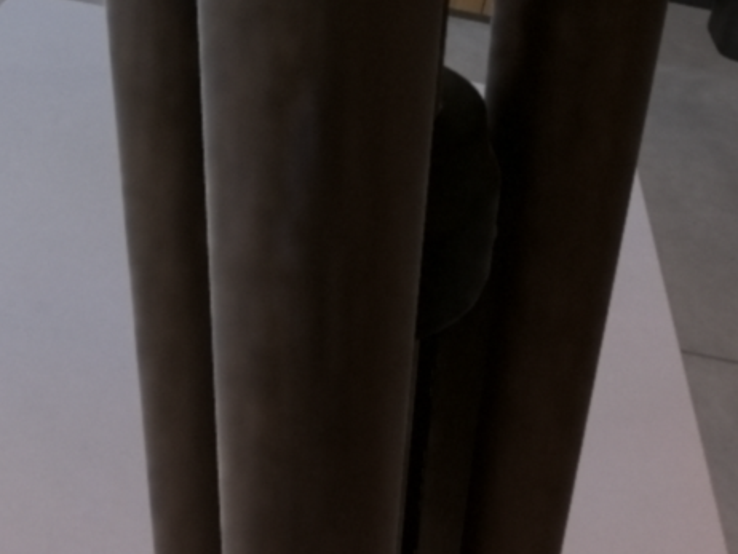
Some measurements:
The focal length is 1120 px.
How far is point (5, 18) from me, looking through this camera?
It's roughly 697 millimetres from the lens.
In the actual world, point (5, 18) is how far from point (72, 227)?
It comes to 239 millimetres.
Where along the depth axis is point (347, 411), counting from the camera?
I'd estimate 99 millimetres.
